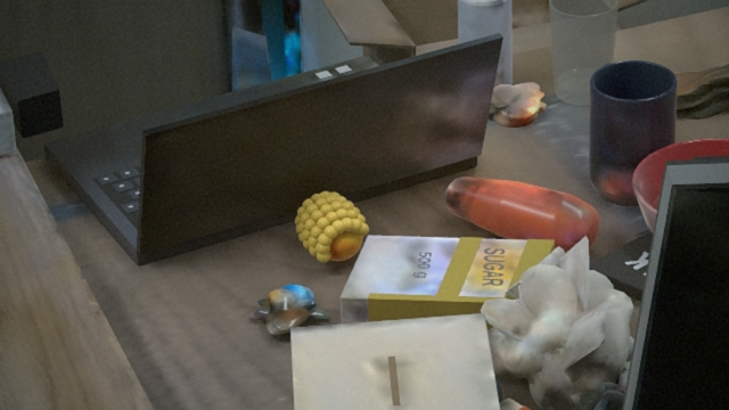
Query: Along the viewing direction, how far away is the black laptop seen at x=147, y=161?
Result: 2.18 m
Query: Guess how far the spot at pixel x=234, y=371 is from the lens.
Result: 2.14 m
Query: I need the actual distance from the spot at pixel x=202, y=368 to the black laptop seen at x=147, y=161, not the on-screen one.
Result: 0.18 m
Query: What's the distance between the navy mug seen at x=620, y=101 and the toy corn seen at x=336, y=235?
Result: 0.28 m
